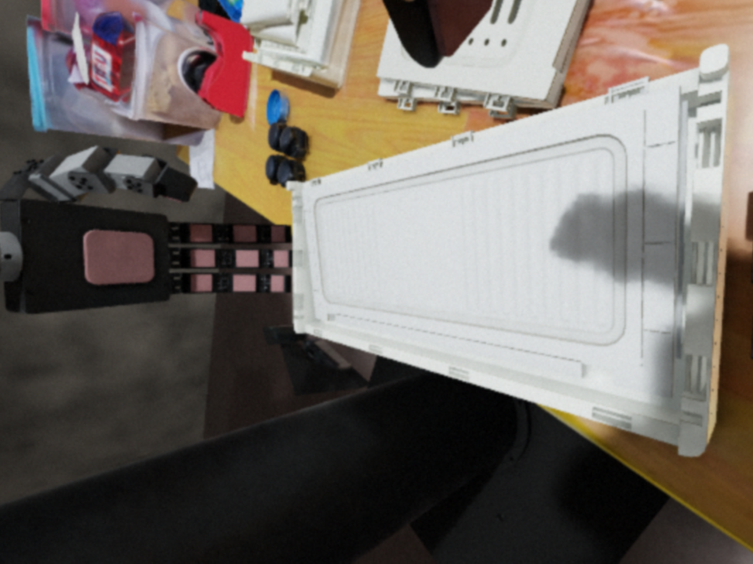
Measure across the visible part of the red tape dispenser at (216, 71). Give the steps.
True span ≈ 15.4 cm
Opposite edges: (205, 102), (235, 22)
Span in the image = √((235 - 205)² + (102 - 22)²) = 85 px
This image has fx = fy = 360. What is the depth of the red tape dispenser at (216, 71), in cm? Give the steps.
Depth = focal length · true span / span in the image = 360 · 15.4 / 85 = 65.2 cm
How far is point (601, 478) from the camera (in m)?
0.485
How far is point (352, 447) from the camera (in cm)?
36.9
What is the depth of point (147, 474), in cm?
28.5
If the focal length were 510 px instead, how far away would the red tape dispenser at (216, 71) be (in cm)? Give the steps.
Depth = focal length · true span / span in the image = 510 · 15.4 / 85 = 92.4 cm
